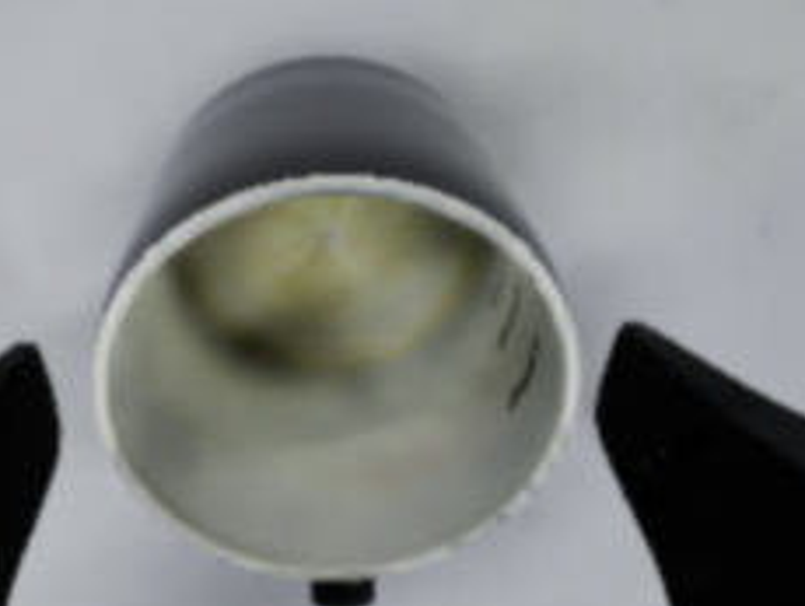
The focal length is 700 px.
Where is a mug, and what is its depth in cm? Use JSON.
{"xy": [295, 313], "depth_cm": 19.7}
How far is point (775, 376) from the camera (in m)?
0.226
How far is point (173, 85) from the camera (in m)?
0.180
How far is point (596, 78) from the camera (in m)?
0.181
